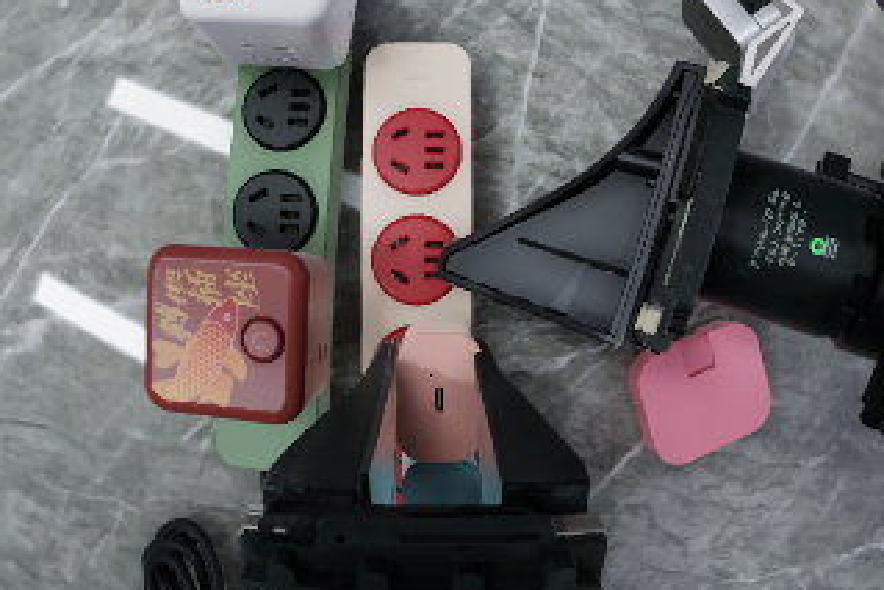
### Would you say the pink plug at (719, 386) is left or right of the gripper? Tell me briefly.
To bring the tool in line with the pink plug at (719, 386), nudge it right.

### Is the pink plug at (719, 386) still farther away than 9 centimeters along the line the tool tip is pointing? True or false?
False.

